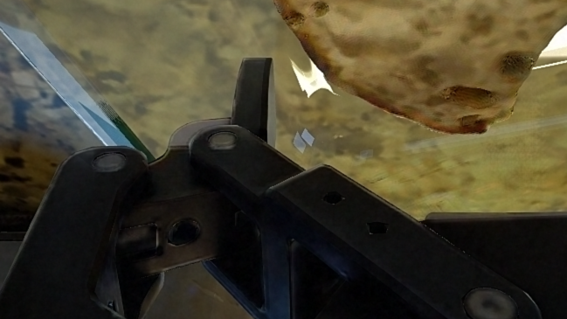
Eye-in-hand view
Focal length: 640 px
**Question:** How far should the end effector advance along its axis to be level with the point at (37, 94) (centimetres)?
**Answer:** 4.3 centimetres

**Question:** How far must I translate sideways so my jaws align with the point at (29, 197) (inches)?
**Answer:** left 5.8 inches

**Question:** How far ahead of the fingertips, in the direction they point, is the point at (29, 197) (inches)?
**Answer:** 2.6 inches

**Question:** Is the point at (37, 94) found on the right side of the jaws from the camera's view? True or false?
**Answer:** false

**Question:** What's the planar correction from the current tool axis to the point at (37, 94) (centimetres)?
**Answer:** left 12.5 centimetres; down 2.5 centimetres

